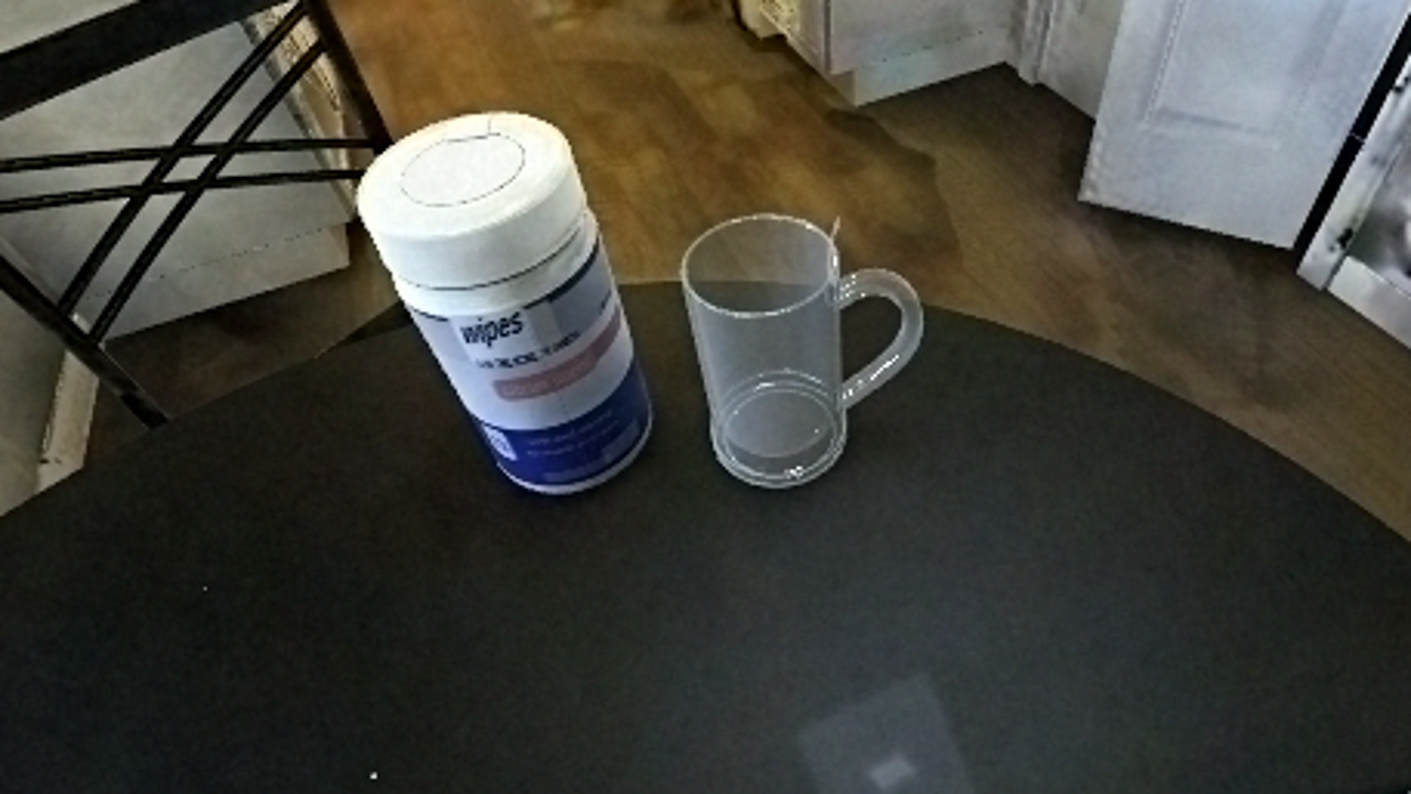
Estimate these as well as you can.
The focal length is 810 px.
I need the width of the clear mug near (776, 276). Roughly 12.9 centimeters.
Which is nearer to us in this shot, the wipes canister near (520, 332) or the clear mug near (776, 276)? It's the wipes canister.
